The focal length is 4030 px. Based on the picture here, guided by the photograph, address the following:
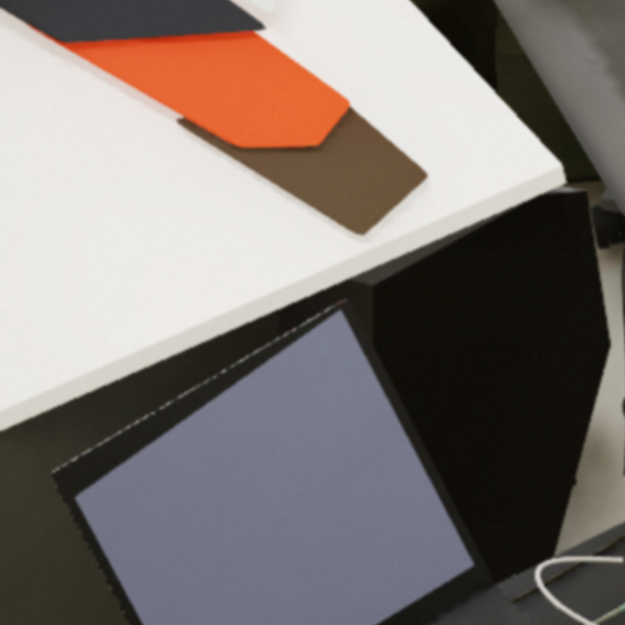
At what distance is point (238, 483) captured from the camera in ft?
13.398

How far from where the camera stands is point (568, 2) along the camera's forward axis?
547.6 centimetres

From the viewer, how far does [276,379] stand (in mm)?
4096

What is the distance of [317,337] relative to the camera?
4.110 m

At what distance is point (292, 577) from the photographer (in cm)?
410.4

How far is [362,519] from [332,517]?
0.110ft

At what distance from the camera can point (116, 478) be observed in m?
4.041

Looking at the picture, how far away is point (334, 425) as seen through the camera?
13.507 ft

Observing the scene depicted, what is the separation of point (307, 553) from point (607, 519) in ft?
4.348

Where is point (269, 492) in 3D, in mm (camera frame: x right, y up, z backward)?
(-44, -183, -4095)

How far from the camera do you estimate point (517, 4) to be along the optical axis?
5.499 metres

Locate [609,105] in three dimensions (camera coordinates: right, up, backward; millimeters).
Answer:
(390, 272, -5280)

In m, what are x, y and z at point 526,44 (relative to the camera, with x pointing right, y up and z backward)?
(0.290, 0.363, -5.445)

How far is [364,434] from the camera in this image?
13.543 feet
